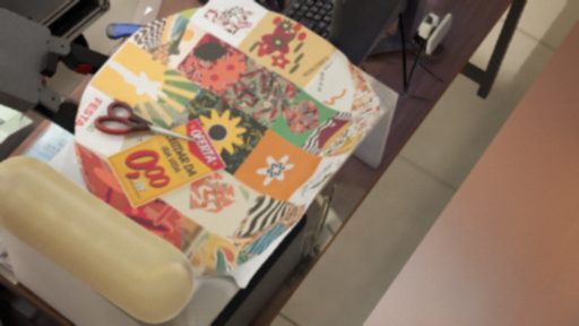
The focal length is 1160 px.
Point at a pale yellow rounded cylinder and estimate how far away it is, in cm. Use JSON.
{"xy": [81, 243], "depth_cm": 185.3}
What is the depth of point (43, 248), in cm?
189.1
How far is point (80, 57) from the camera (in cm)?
226.0
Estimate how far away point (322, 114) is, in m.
2.130
